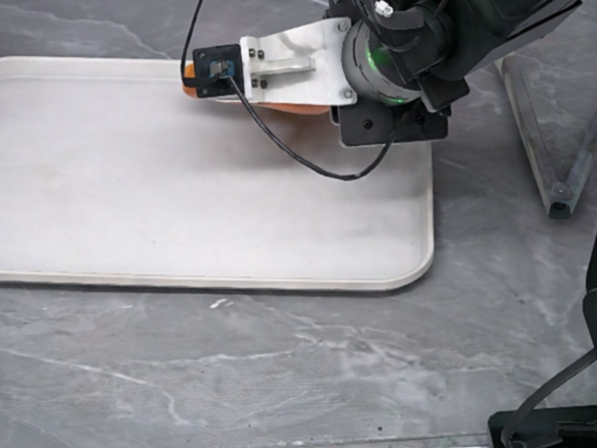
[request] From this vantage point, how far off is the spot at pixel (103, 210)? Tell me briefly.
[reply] 164 cm, roughly.
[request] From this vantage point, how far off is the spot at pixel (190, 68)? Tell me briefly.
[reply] 168 cm, roughly.
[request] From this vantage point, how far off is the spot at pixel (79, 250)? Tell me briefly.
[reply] 161 cm, roughly.
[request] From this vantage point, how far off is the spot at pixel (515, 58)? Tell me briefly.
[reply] 173 cm, roughly.
